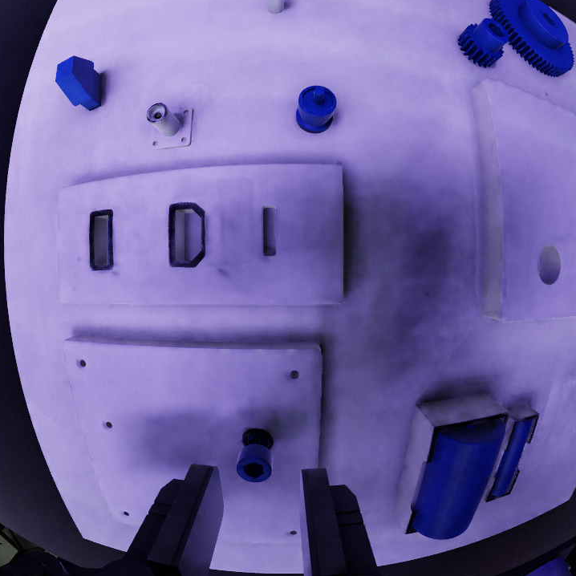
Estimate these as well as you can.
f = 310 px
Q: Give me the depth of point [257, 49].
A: 10.3 centimeters or so.
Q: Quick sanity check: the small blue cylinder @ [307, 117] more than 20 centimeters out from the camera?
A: no
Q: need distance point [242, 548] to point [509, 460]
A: Roughly 15.3 centimeters in a straight line.
